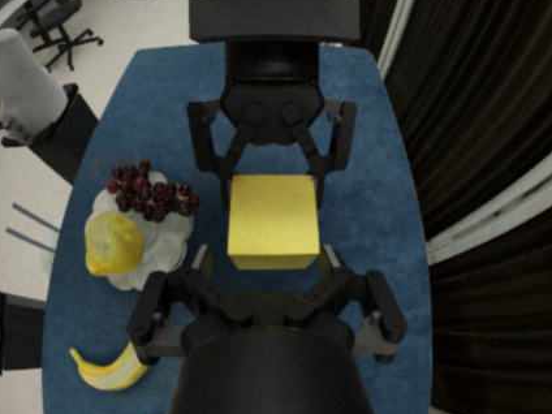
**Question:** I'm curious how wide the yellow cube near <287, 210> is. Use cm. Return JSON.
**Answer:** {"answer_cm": 6.9}

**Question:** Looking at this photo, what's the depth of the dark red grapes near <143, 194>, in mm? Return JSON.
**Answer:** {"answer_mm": 295}

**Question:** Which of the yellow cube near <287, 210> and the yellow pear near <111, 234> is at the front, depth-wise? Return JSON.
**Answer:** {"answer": "yellow cube"}

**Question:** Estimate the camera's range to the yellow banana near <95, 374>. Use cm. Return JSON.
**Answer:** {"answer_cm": 23.4}

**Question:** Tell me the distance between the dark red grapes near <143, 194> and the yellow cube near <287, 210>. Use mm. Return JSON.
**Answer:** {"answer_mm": 182}

